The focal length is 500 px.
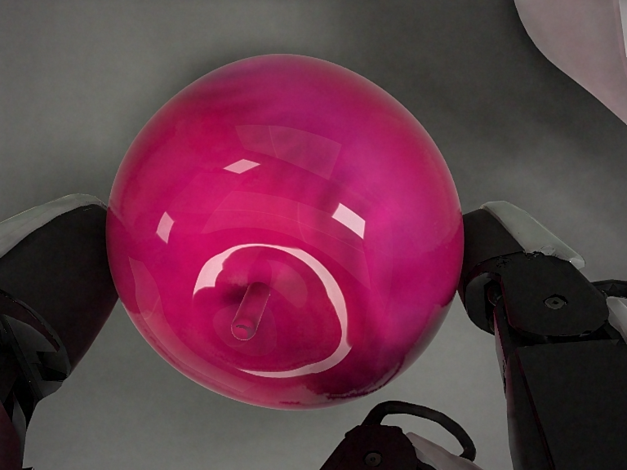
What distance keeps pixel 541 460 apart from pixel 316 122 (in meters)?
0.059

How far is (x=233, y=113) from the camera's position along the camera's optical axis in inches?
3.41

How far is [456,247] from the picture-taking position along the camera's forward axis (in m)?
0.096

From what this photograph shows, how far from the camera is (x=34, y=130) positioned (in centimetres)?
15.9

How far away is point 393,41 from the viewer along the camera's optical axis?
0.137 m

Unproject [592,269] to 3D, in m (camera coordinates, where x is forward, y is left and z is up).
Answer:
(0.161, -0.089, -0.011)

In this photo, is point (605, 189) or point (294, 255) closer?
point (294, 255)

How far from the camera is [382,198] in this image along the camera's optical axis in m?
0.084

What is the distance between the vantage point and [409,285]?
0.089 m

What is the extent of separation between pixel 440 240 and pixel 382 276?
0.013 m

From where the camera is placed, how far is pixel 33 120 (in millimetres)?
158

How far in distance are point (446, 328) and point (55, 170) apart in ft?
0.465

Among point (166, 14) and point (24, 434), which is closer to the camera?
point (24, 434)

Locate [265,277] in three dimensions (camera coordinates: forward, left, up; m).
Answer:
(0.093, 0.009, -0.008)

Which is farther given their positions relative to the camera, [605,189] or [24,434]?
[605,189]

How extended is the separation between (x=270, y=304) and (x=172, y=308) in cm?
1.9

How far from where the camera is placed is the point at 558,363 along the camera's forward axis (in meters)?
0.075
